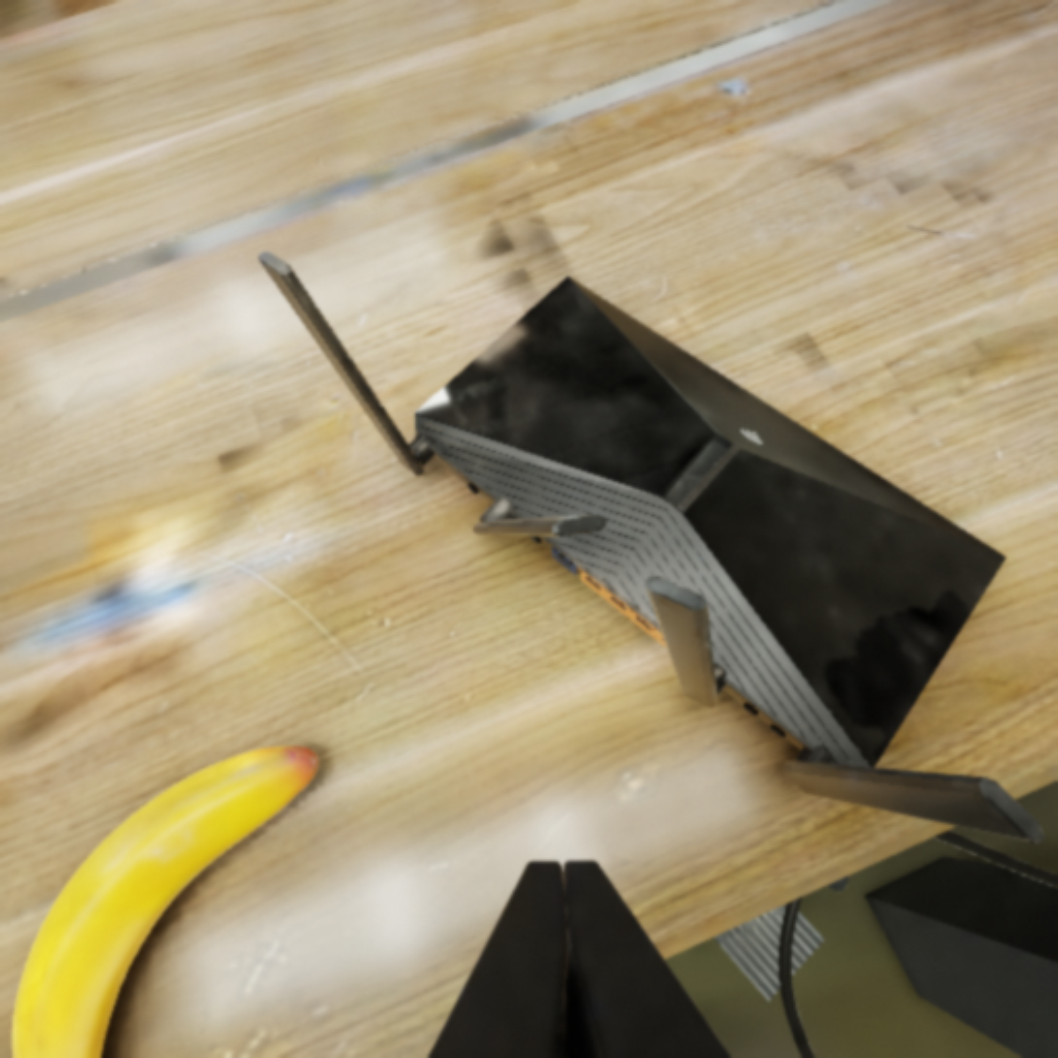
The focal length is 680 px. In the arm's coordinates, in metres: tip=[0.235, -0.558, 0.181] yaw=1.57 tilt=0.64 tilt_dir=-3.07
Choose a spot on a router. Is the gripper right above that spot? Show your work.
Router: pixel (765, 511)
Going straight down, the gripper lands at: (568, 821)
Offset right in the image ≈ 0.094 m
Offset up in the image ≈ 0.131 m
Image right, in the arm's axes = (cos(yaw), sin(yaw)) = (cos(1.57), sin(1.57)) = (0.001, 1.000)
Image up, in the arm's axes = (-sin(yaw), cos(yaw)) = (-1.000, 0.001)
Move = offset right × image right + offset up × image up = 0.094 × (0.001, 1.000) + 0.131 × (-1.000, 0.001) = (-0.131, 0.094) m
New position = tip + move = (0.235, -0.558) + (-0.131, 0.094) = (0.104, -0.464) m
Length of the move = √((-0.131)² + 0.094²) = 0.161 m
Lined up (within 0.02 m)? 0.161 ≥ 0.02, so no
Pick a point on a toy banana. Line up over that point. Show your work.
Toy banana: pixel (149, 864)
Going straight down, the gripper lands at: (568, 821)
Offset right in the image ≈ -0.166 m
Offset up in the image ≈ -0.014 m
Image right, in the arm's axes = (cos(yaw), sin(yaw)) = (cos(1.57), sin(1.57)) = (0.001, 1.000)
Image up, in the arm's axes = (-sin(yaw), cos(yaw)) = (-1.000, 0.001)
Move = offset right × image right + offset up × image up = -0.166 × (0.001, 1.000) + (-0.014) × (-1.000, 0.001) = (0.014, -0.166) m
New position = tip + move = (0.235, -0.558) + (0.014, -0.166) = (0.249, -0.724) m
Length of the move = √(0.014² + (-0.166)²) = 0.167 m
Lined up already (within 0.02 m)? 0.167 ≥ 0.02, so no
